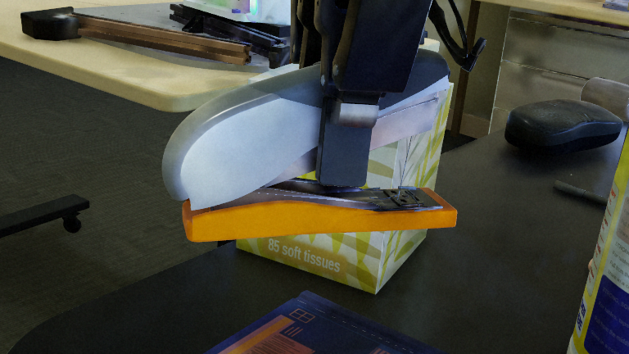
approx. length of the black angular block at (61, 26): 7.9 cm.
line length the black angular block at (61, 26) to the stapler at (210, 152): 76.7 cm.
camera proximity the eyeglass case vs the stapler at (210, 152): The stapler.
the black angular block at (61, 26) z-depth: 96.8 cm.
